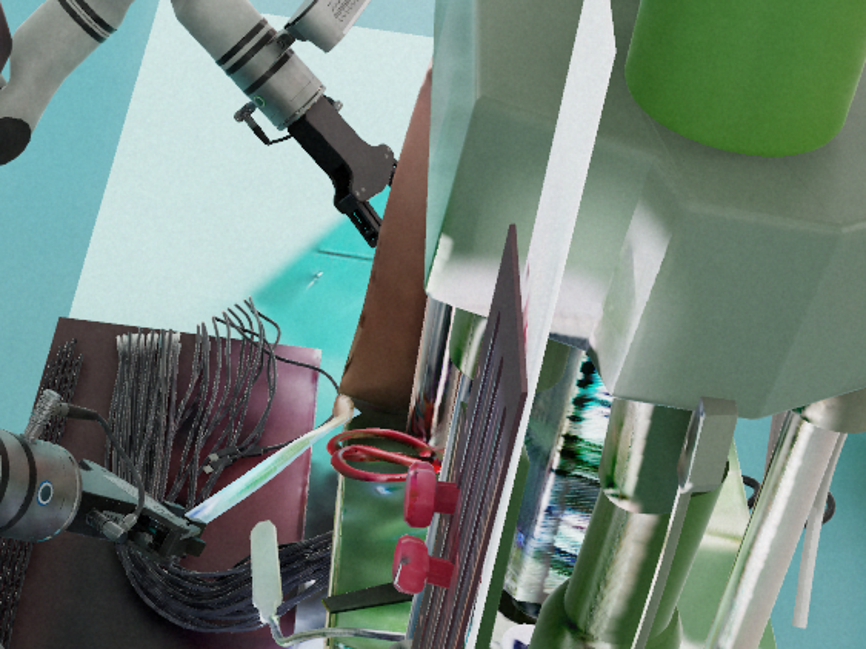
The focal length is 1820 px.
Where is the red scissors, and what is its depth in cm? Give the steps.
Pixel: (422, 449)
Edges: (332, 455), (438, 455)
Apparent size = 438 - 332 = 106 px
Real size: about 7.6 cm
Depth = focal length * real size / apparent size = 1820 * 7.6 / 106 = 130.5 cm
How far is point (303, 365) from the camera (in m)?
1.71
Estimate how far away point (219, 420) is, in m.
1.65
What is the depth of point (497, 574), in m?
0.87
